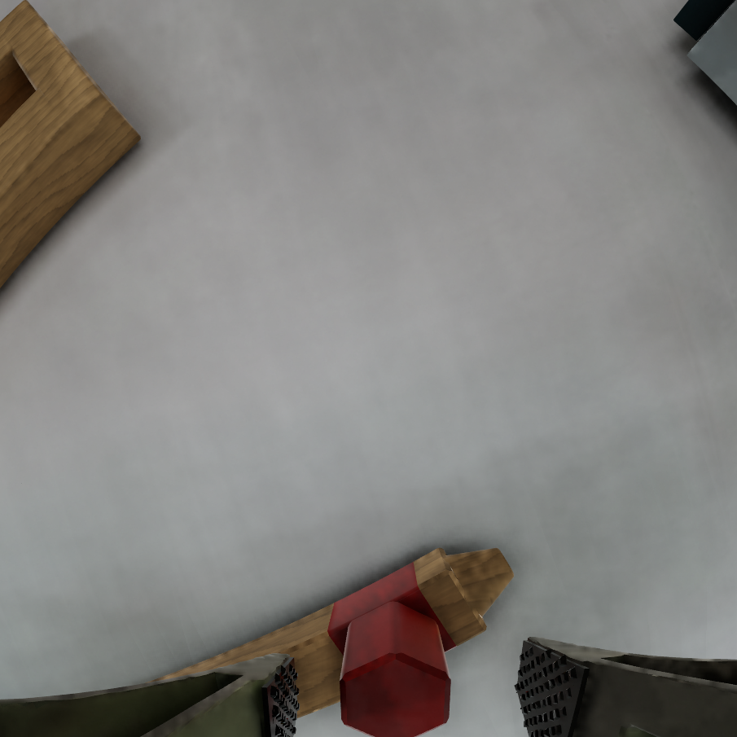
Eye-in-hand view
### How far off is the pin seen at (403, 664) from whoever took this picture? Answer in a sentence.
The pin seen at (403, 664) sits 6.6 cm from the camera.

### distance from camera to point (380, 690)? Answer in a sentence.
From the viewpoint of this photo, point (380, 690) is 6.6 cm away.

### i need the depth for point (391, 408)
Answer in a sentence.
From the viewpoint of this photo, point (391, 408) is 11.5 cm away.

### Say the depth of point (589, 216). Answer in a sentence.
In camera coordinates, point (589, 216) has a depth of 11.6 cm.

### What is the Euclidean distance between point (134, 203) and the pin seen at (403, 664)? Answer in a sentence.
The segment joining point (134, 203) and the pin seen at (403, 664) has a length of 12.3 cm.

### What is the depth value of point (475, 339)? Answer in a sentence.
From the lens, point (475, 339) is about 11.5 cm away.

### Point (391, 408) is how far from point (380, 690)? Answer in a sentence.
Point (380, 690) and point (391, 408) sit about 6.3 cm from each other.

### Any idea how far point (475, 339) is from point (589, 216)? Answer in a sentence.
A straight line from point (475, 339) to point (589, 216) would be 4.5 cm long.

